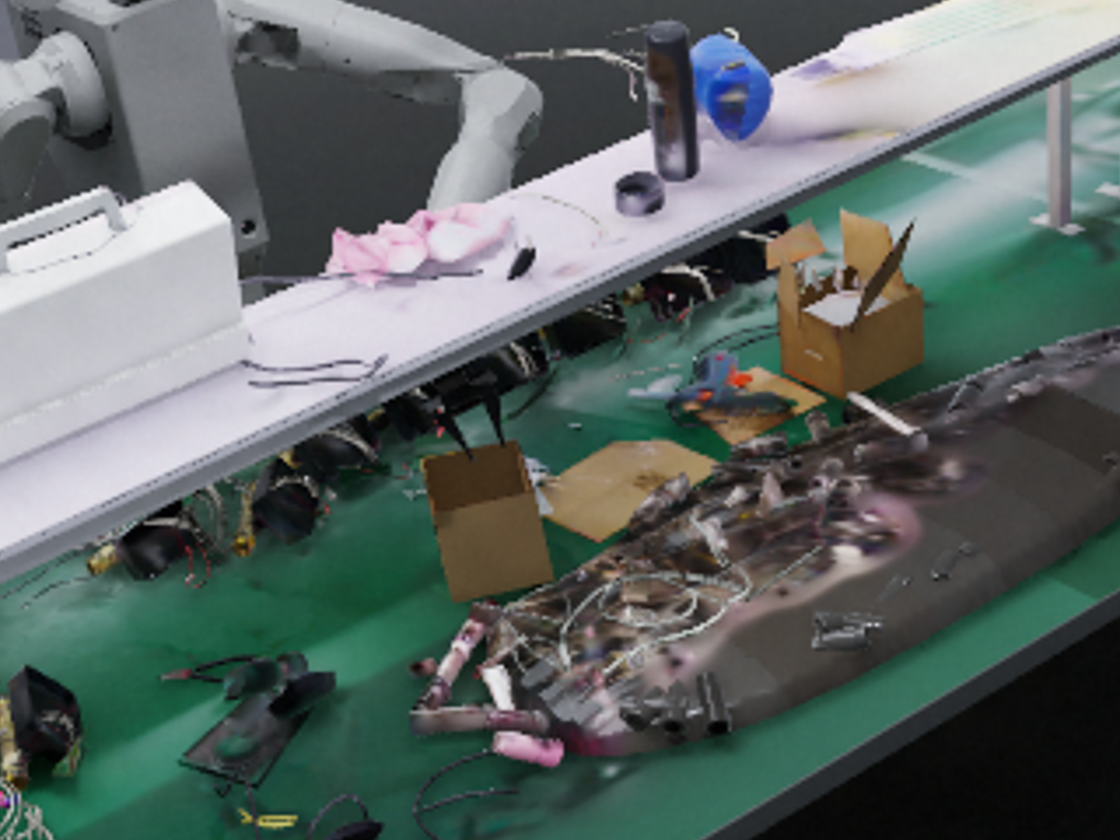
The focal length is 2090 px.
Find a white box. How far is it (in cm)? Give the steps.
Position in the image: (8, 355)
Edges: (29, 213), (118, 419)
Apparent size = sqrt((118 - 29)^2 + (419 - 213)^2) = 224 px
Real size: about 27.5 cm
Depth = focal length * real size / apparent size = 2090 * 27.5 / 224 = 256.6 cm
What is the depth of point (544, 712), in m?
2.560
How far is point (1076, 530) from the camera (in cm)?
266.7
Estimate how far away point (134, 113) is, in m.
3.053
